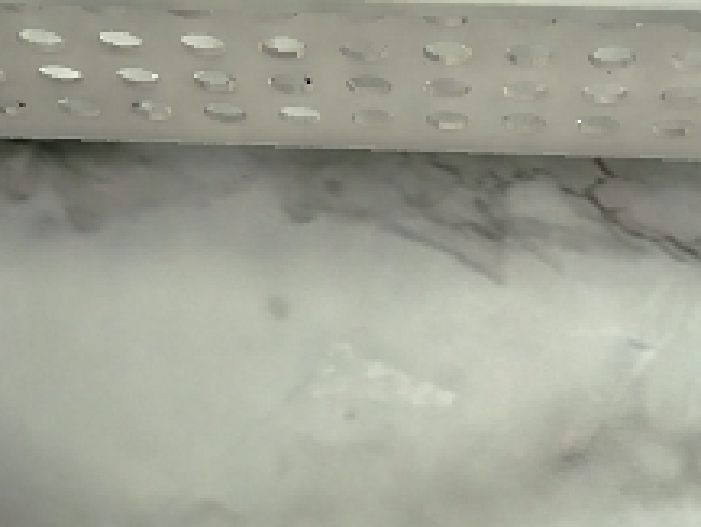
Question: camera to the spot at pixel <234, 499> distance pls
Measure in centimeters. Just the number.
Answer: 33.0

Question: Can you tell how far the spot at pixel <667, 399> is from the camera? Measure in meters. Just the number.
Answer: 0.332

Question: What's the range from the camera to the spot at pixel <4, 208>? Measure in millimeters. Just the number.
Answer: 356

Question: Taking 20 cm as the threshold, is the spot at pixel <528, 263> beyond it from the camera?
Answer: Yes

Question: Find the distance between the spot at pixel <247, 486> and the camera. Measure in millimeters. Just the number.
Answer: 331

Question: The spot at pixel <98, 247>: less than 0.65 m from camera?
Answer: Yes

